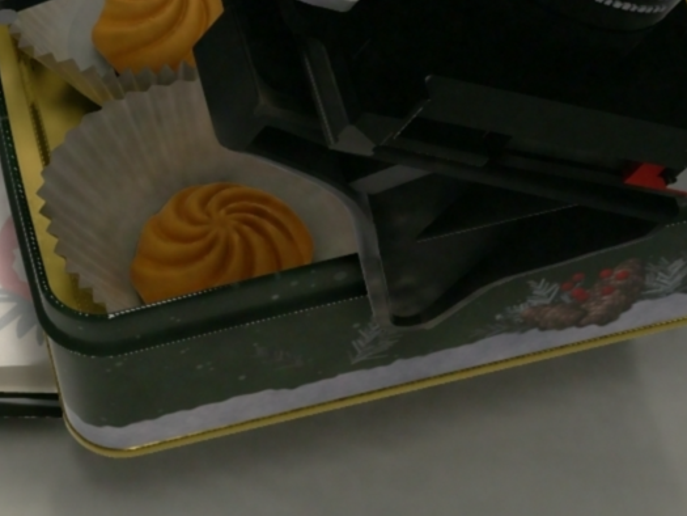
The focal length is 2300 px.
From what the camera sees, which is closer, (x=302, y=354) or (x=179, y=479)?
(x=302, y=354)

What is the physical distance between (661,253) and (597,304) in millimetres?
20

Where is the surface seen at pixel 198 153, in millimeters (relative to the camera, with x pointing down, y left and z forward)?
(-25, 35, 560)

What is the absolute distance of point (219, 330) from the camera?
0.49m

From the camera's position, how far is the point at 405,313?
49.4 cm

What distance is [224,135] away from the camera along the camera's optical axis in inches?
15.23

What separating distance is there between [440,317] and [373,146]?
120mm

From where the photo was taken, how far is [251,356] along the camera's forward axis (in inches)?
19.88

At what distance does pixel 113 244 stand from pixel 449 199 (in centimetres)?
11.9

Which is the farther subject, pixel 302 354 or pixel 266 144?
pixel 302 354

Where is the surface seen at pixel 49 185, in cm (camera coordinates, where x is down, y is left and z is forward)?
(-1.7, 6.8, 53.5)

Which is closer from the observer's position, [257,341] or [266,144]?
[266,144]

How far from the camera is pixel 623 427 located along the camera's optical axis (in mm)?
592

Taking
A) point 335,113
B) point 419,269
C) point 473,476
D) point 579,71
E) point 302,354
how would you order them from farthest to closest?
point 473,476
point 302,354
point 419,269
point 579,71
point 335,113

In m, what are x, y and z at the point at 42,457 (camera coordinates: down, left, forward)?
(0.050, 0.076, 0.580)

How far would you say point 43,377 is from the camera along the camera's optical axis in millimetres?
587

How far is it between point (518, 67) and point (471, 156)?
0.073ft

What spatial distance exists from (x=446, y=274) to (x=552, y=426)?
0.12m

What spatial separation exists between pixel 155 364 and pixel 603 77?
138mm

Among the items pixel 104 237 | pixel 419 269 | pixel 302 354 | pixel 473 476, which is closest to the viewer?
pixel 419 269

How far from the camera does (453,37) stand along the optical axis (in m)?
0.39

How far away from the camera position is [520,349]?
53.3 centimetres

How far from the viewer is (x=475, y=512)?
577 millimetres
